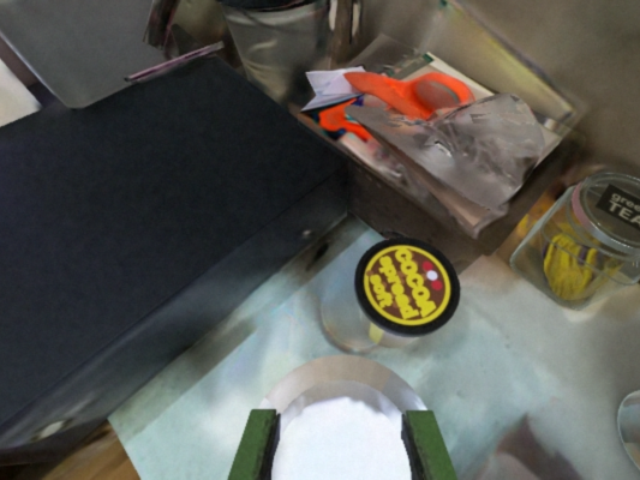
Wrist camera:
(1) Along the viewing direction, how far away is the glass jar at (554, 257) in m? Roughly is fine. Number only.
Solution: 0.35
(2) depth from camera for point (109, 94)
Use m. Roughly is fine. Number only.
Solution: 0.45
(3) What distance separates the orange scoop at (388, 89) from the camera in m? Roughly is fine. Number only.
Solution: 0.37
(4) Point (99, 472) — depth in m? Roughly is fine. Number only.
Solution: 0.73
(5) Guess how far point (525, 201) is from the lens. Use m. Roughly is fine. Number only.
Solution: 0.32
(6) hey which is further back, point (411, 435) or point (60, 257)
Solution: point (60, 257)
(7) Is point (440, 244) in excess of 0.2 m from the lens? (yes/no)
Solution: Yes.
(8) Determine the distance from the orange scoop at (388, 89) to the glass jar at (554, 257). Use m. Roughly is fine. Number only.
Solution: 0.26
